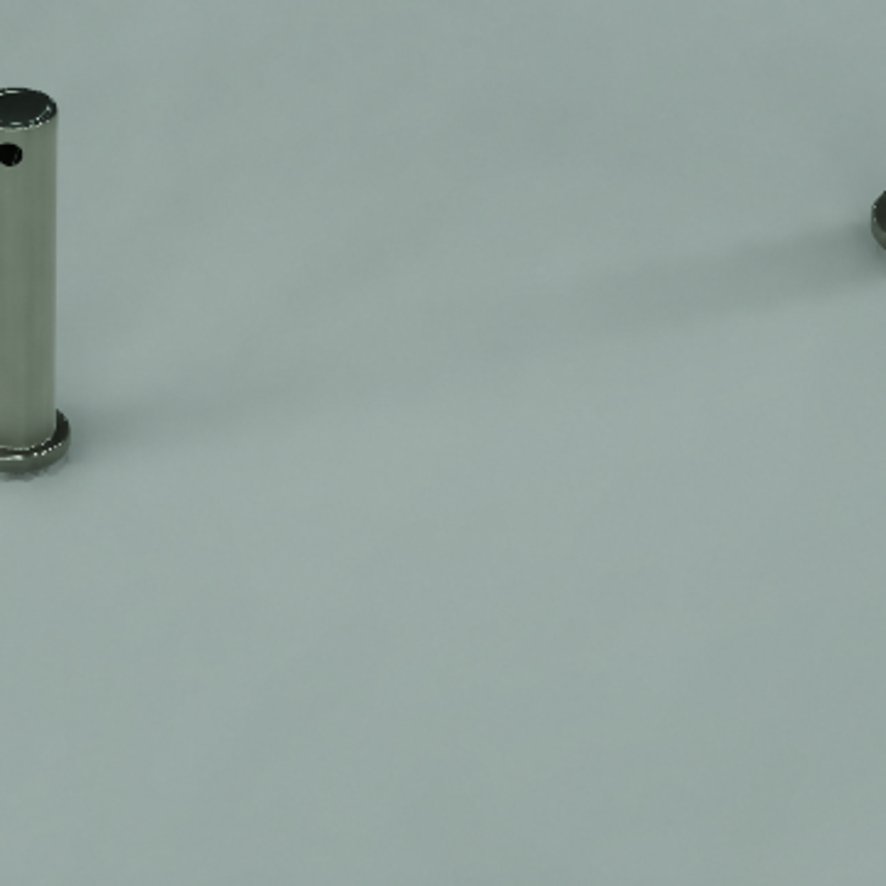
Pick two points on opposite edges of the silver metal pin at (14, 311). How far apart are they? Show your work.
Actual span: about 6.6 cm
Edges: (14, 88), (14, 472)
Apparent span = 472 - 88 = 384 px
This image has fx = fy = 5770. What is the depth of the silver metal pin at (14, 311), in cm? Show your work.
Depth = focal length * actual span / apparent span = 5770 * 6.6 / 384 = 99.2 cm
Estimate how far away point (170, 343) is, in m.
0.98
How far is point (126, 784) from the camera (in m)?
0.87
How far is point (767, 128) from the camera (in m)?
1.04
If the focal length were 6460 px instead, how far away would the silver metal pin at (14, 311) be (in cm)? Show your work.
Depth = focal length * actual span / apparent span = 6460 * 6.6 / 384 = 111.0 cm
